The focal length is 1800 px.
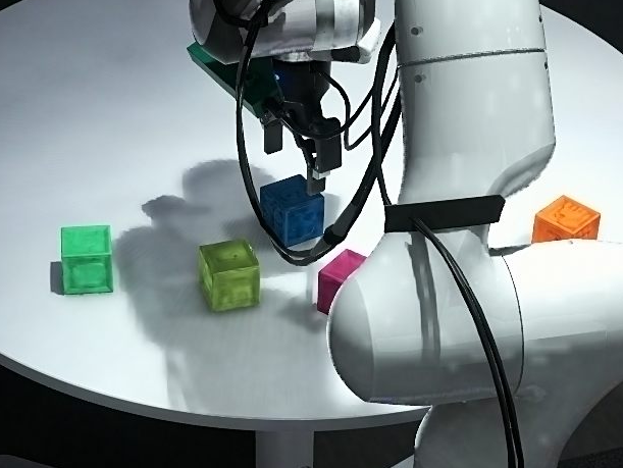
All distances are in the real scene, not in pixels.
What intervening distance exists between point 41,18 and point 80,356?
710 millimetres

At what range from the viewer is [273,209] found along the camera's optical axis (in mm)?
2038

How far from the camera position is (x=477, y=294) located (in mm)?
1274

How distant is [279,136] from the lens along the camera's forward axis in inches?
80.20

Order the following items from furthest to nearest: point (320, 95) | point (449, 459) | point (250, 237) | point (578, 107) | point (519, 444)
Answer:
1. point (578, 107)
2. point (250, 237)
3. point (320, 95)
4. point (449, 459)
5. point (519, 444)

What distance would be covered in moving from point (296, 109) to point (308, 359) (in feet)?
0.891

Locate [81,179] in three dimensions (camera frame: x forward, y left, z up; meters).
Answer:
(2.141, 0.273, 0.064)

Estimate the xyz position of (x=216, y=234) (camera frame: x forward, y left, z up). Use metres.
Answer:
(2.061, 0.108, 0.000)

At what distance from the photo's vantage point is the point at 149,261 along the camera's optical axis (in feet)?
6.617

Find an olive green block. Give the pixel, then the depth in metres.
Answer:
(230, 273), 1.921 metres

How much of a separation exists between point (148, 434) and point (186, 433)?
0.060m

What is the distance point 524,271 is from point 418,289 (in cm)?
8.2

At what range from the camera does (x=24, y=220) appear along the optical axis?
6.802 ft

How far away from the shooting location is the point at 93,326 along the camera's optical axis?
1.923 metres

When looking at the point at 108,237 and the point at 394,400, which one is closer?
the point at 394,400

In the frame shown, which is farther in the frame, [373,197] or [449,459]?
[373,197]

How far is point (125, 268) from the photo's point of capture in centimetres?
200.6

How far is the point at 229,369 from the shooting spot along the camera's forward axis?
6.144 ft
